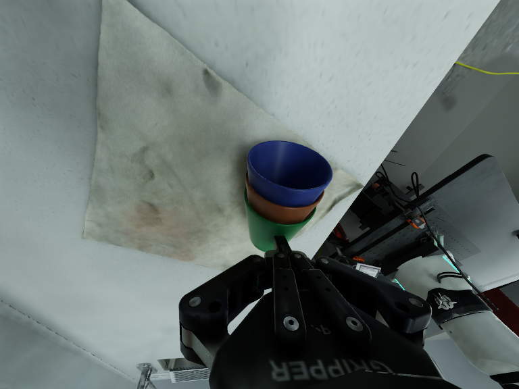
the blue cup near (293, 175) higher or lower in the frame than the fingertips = higher
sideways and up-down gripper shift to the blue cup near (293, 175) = 22 mm right; 69 mm up
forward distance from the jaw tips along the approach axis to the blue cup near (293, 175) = 35 mm
